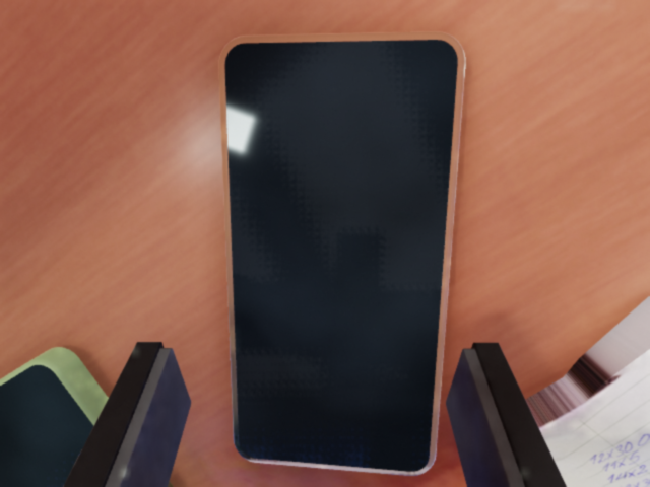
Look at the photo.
Q1. Distance of the phone near [310, 369] from the lens?
A1. 14.3 cm

Q2. Checking: how far is the point at [439, 81] from my camera right now?
A2. 12.0 cm

Q3. Checking: how far is the point at [295, 316] from my camera right now?
A3. 14.0 cm

Q4. Would the point at [309, 332] be more than 10 cm from the camera in this shot?
A4. Yep

